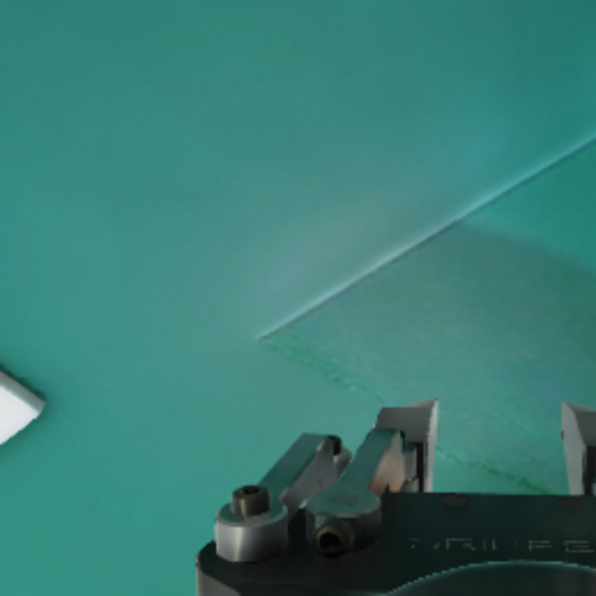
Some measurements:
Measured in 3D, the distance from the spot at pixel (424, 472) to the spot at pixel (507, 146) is 157 millimetres.
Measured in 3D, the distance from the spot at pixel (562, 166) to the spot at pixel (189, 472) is 222 millimetres.
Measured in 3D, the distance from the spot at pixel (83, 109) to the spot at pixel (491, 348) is 179 millimetres.
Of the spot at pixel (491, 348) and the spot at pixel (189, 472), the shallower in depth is the spot at pixel (491, 348).
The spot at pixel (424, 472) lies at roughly 173 millimetres from the camera.
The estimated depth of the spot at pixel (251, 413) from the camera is 375 millimetres.
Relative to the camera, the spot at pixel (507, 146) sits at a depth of 291 millimetres.
